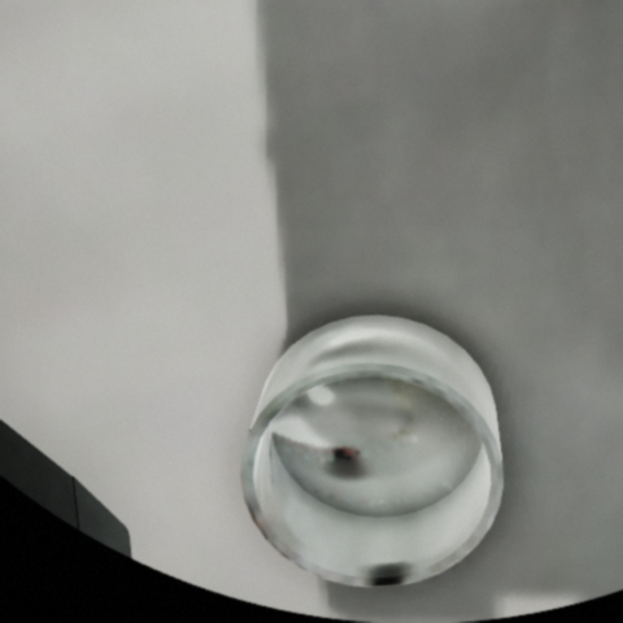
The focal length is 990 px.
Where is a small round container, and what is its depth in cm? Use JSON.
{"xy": [388, 470], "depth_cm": 13.0}
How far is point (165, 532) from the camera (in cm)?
13.8
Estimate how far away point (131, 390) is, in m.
0.129
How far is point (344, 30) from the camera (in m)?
0.111
